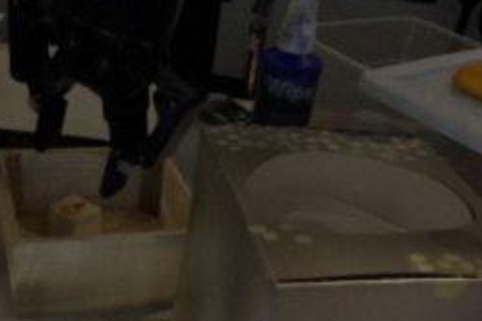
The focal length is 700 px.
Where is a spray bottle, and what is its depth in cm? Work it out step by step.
Location: (279, 78)
Endpoints: (255, 84), (316, 94)
Size in pixels = sqrt((316 - 255)**2 + (94 - 84)**2) = 62 px
Real size ~ 5.0 cm
Depth = focal length * real size / size in pixels = 700 * 5.0 / 62 = 56.5 cm
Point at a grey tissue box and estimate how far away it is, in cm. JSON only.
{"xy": [279, 314], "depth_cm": 23.4}
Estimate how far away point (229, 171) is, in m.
0.280
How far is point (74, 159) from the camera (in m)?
0.553
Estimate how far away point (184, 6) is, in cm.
93.8
